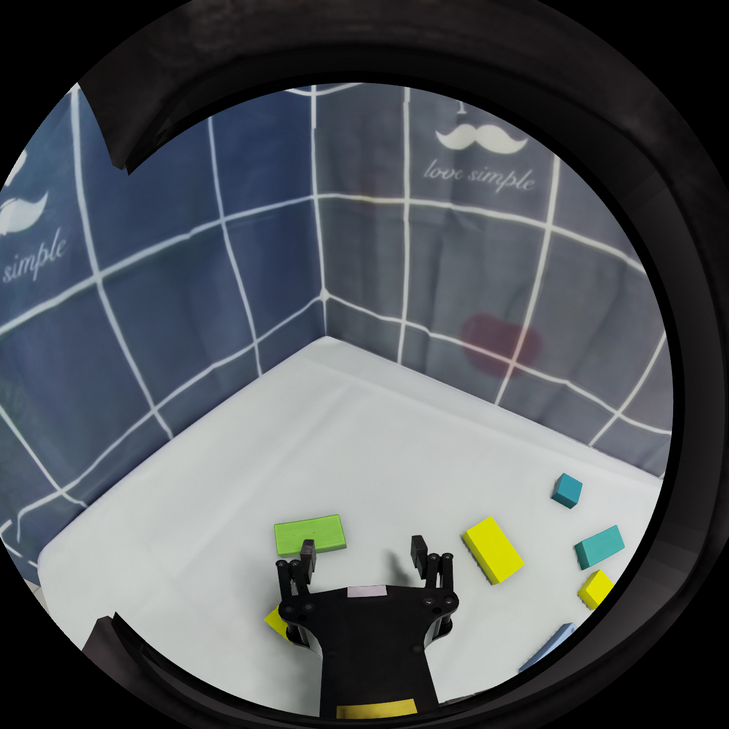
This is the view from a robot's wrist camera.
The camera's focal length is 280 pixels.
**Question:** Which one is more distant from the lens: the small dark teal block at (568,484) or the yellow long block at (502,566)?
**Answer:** the small dark teal block

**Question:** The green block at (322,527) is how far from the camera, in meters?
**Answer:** 0.211 meters

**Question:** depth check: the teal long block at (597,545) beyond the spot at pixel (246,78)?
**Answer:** yes

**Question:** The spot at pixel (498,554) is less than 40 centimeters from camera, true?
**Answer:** yes

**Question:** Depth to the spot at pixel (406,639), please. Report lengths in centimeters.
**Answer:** 7.7 centimeters

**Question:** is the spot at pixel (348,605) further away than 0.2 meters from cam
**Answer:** no

